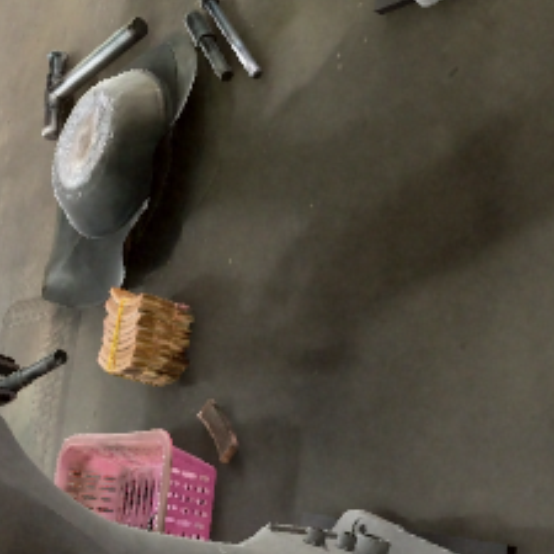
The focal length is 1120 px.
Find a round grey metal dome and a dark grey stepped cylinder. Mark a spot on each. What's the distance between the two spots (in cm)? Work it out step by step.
Round grey metal dome: pixel (124, 129), depth ≈ 122.0 cm
Dark grey stepped cylinder: pixel (48, 365), depth ≈ 104.7 cm
Difference in the image plane ≈ 26.1 cm
Depth difference = 122.0 − 104.7 = 17.3 cm
Straight-line distance = √(difference in the image plane² + depth difference²) = √(26.1² + 17.3²) = 31.3 cm
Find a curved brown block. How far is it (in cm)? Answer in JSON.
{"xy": [222, 437], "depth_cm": 101.3}
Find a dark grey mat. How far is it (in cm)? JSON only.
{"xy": [92, 267], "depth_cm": 130.3}
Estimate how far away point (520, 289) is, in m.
0.77
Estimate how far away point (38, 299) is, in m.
1.42
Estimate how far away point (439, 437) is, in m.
0.81
